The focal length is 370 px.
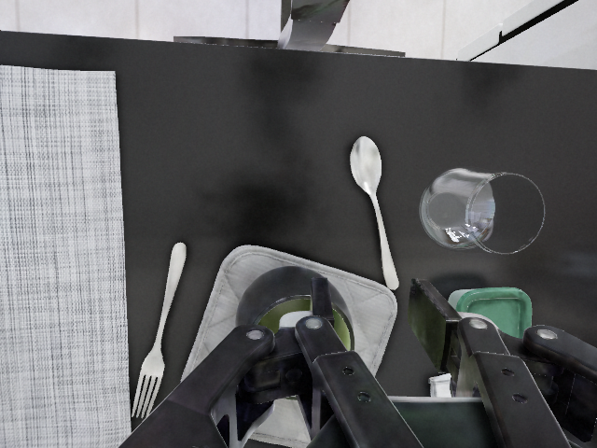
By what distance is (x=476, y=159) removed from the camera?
425 millimetres

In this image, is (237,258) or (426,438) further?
(237,258)

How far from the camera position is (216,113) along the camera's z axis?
380mm

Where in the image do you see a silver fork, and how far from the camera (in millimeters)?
(152,361), 391 millimeters

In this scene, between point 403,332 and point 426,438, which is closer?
point 426,438

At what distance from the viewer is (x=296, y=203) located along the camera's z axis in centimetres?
40.0

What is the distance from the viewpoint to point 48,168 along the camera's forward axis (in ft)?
1.184

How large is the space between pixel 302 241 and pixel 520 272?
10.62 inches

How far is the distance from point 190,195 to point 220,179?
0.115 feet

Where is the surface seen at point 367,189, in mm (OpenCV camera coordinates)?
(76, -38, 404)

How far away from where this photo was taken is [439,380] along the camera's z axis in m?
0.434

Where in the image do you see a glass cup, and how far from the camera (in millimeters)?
(476, 222), 412 millimeters

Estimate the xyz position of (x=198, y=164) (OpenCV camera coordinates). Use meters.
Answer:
(-0.104, -0.061, 0.382)

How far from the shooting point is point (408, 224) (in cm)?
42.1

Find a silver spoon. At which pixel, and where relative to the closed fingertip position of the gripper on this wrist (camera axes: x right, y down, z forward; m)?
(367, 161), offset (0.044, -0.101, 0.237)

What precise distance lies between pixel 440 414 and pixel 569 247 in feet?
1.560

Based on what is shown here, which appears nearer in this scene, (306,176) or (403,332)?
(306,176)

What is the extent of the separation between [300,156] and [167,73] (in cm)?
15.7

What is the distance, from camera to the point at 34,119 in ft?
1.159

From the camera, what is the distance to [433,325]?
0.452 ft
